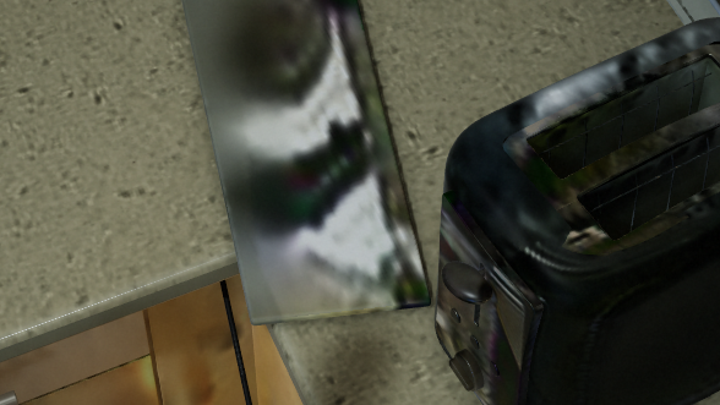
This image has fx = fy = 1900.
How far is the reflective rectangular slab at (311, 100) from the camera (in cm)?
138.7
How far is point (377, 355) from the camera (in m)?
1.268
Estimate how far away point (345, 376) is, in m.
1.259
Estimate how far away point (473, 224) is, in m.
1.113
